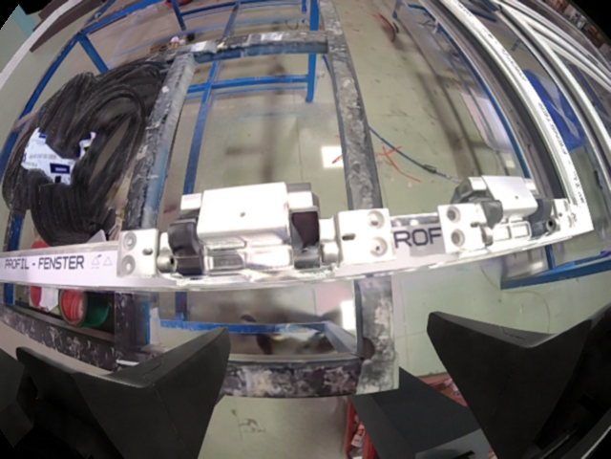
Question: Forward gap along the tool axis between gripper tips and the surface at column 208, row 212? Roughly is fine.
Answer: 10 cm.

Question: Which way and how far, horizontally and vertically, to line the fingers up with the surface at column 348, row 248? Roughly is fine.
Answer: 2 cm right, 2 cm up.

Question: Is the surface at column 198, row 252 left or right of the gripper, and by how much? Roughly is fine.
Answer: 9 cm left.

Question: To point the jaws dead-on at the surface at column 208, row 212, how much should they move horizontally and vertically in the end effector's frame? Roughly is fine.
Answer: 9 cm left, 5 cm up.

